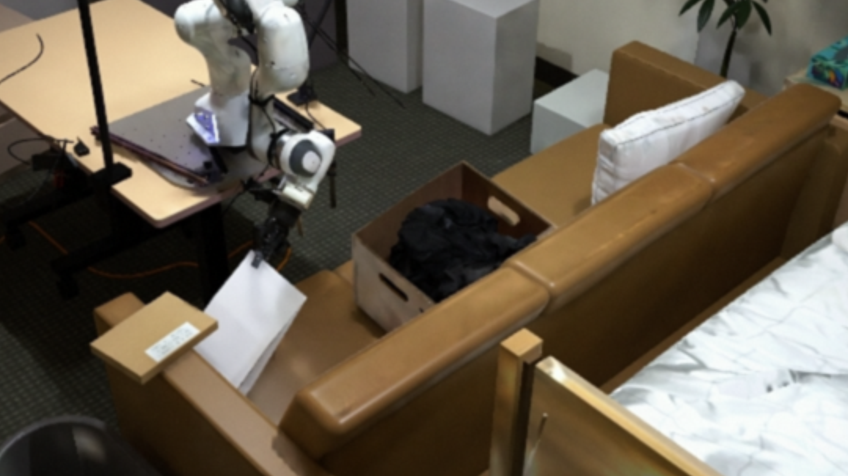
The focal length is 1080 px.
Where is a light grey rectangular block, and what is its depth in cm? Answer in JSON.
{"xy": [475, 36], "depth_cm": 417.2}
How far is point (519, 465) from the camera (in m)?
2.08
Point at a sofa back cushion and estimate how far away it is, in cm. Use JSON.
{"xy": [556, 261], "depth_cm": 236.3}
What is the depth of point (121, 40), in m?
3.46
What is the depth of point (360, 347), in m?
2.73
